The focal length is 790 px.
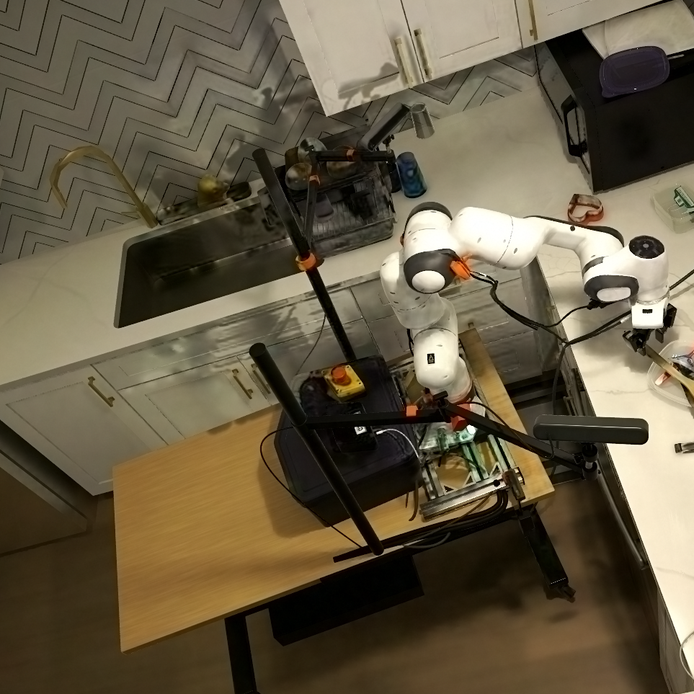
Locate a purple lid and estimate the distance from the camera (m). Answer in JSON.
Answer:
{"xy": [643, 64], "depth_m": 2.092}

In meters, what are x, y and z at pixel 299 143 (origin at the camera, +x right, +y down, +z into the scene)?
(-0.170, -0.728, 2.821)

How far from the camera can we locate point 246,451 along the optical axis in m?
2.390

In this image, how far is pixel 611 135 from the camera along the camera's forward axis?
7.104 feet

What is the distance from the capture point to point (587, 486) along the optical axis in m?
2.782

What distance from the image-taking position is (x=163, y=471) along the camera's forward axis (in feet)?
7.982

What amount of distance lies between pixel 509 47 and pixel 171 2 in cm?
102.2

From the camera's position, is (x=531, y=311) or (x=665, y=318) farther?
(x=531, y=311)

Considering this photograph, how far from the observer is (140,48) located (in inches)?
98.21

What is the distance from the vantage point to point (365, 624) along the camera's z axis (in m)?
2.737

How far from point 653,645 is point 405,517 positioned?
95.5 centimetres

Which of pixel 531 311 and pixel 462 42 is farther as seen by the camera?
pixel 531 311

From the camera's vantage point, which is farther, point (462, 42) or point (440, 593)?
point (440, 593)

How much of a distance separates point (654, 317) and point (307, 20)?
47.16 inches

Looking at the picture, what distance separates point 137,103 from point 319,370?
3.755 ft

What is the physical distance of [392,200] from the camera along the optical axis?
2557 mm

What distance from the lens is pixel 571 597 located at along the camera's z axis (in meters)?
2.536

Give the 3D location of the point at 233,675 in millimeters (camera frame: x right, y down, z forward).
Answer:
(-374, 1078, 2597)
